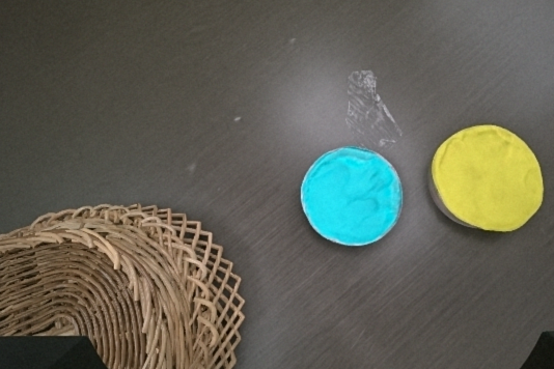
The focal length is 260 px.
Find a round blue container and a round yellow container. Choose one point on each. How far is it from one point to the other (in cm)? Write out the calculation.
Round blue container: pixel (349, 180), depth ≈ 22.9 cm
Round yellow container: pixel (474, 162), depth ≈ 22.5 cm
Difference in the image plane ≈ 10.9 cm
Depth difference = 22.9 - 22.5 = 0.4 cm
Straight-line distance = sqrt(difference in the image plane^2 + depth difference^2) = sqrt(10.9^2 + 0.4^2) = 10.9 cm
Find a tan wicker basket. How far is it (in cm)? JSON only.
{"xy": [115, 261], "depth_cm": 17.1}
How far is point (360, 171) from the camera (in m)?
0.230
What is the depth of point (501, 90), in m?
0.255
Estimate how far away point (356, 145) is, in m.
0.255
